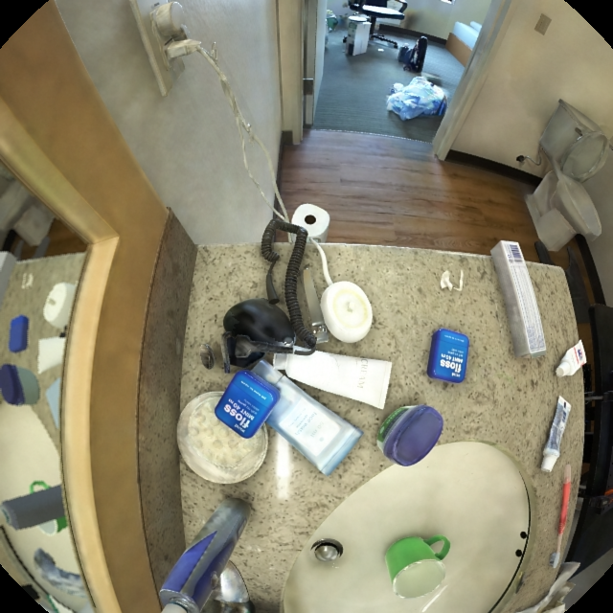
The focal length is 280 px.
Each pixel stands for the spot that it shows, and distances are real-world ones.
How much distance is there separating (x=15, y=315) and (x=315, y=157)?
1.641 m

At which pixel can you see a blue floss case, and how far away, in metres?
[243, 402], 0.215 metres

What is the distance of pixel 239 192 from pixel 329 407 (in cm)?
49.3

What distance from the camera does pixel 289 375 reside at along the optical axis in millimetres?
237

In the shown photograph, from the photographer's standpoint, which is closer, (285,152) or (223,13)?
(223,13)

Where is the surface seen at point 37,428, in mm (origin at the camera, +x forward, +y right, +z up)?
(85, -141, -64)

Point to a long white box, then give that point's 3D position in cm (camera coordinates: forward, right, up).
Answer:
(524,338), at (24.7, 25.1, -3.7)

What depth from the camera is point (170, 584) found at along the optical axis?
0.259 ft

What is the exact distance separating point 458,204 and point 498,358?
1.465m

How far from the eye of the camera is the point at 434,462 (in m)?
0.315

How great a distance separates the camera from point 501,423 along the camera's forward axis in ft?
0.794

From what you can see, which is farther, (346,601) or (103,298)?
(346,601)

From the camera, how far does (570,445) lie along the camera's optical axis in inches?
8.86

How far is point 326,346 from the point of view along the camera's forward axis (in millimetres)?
268

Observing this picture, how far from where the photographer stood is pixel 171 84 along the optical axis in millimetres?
190

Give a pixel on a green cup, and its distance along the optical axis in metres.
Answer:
(421, 563), 0.271 metres

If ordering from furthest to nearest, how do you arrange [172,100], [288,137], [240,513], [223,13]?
1. [288,137]
2. [223,13]
3. [172,100]
4. [240,513]

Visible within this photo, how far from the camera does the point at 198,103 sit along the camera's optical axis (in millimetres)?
275

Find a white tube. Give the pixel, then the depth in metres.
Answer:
(321, 366), 0.234 metres

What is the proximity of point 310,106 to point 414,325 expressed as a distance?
1.638 m

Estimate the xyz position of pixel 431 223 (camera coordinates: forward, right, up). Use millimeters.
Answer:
(1330, 670, 444)
